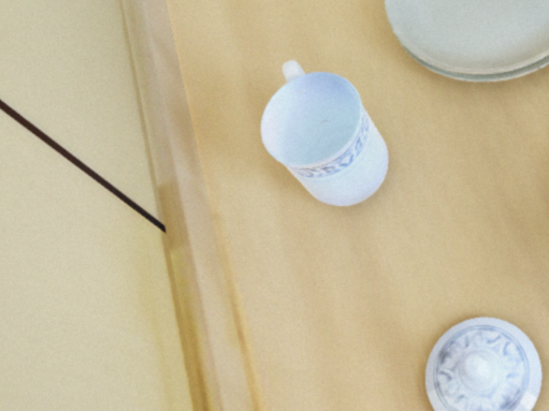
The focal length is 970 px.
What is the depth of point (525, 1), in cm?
86.1
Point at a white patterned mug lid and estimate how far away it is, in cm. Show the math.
Location: (472, 354)
Endpoints: (425, 373), (541, 373)
Size in the image = 541 - 425 = 116 px
Physical size: about 8.8 cm
Depth = focal length * physical size / size in the image = 970 * 8.8 / 116 = 73.6 cm
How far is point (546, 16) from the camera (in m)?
0.848
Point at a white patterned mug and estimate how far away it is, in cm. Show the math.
Location: (324, 137)
Endpoints: (280, 89), (380, 186)
Size in the image = sqrt((380 - 280)^2 + (186 - 89)^2) = 139 px
Physical size: about 11.7 cm
Depth = focal length * physical size / size in the image = 970 * 11.7 / 139 = 81.6 cm
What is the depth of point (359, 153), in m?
0.760
